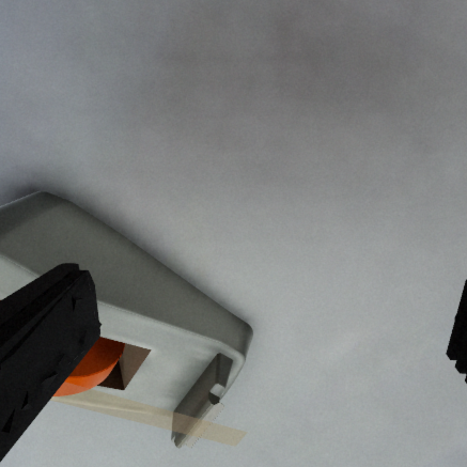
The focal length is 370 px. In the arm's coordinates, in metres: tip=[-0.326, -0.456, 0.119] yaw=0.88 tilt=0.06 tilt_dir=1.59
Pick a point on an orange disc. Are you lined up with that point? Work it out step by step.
Orange disc: pixel (103, 357)
Where the gripper would land: (266, 210)
Error right in the picture ≈ -0.059 m
Error up in the picture ≈ -0.046 m
Picture right, in the arm's axes = (cos(yaw), sin(yaw)) = (cos(0.88), sin(0.88)) = (0.637, 0.771)
Picture up, in the arm's axes = (-sin(yaw), cos(yaw)) = (-0.771, 0.637)
Move = error right * picture right + error up * picture up = -0.059 * (0.637, 0.771) + (-0.046) * (-0.771, 0.637) = (-0.002, -0.075) m
Goal = tip + move = (-0.326, -0.456) + (-0.002, -0.075) = (-0.328, -0.531) m
Distance to move = sqrt((-0.002)^2 + (-0.075)^2) = 0.075 m
Lined up (within 0.02 m)? 0.075 >= 0.02, so no
